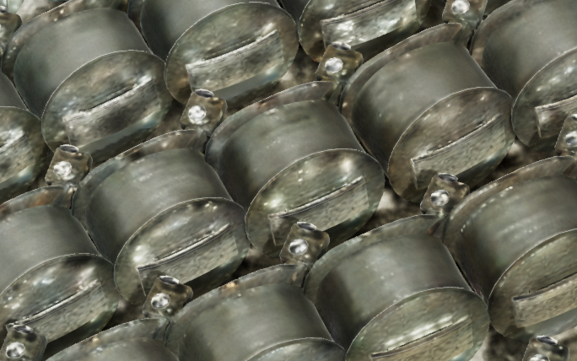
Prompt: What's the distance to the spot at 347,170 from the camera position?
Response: 64.9 cm

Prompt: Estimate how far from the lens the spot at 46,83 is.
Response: 67.7 cm

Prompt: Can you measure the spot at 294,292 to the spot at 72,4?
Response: 9.4 cm

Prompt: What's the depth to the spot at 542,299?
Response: 62.4 cm

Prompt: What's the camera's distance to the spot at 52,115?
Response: 67.6 cm

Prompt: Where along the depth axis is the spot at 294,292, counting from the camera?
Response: 63.0 cm

